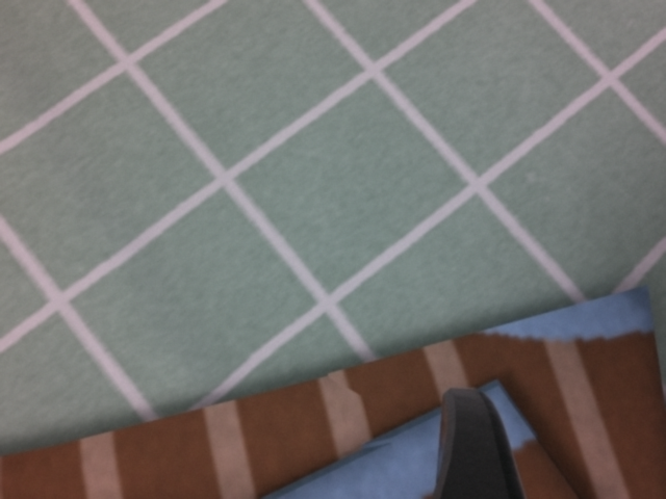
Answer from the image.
The separation between the fingertips and the point at column 464, row 78 measures 10 centimetres.
I need to move sideways to line up with the point at column 413, row 458, and the move is 3 centimetres to the left.
Along the tool axis, the point at column 82, row 349 sits beyond the tool tip by 5 centimetres.
